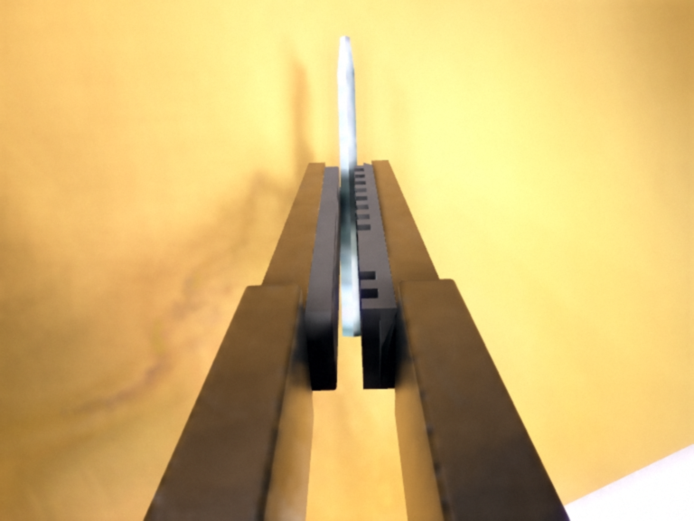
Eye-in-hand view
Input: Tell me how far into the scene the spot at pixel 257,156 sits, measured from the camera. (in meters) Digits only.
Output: 0.118
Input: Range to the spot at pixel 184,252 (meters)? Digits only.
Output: 0.119
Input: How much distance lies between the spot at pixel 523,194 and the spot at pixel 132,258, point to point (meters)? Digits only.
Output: 0.105
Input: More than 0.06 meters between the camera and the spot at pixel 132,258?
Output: Yes
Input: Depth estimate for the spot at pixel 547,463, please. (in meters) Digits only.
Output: 0.118
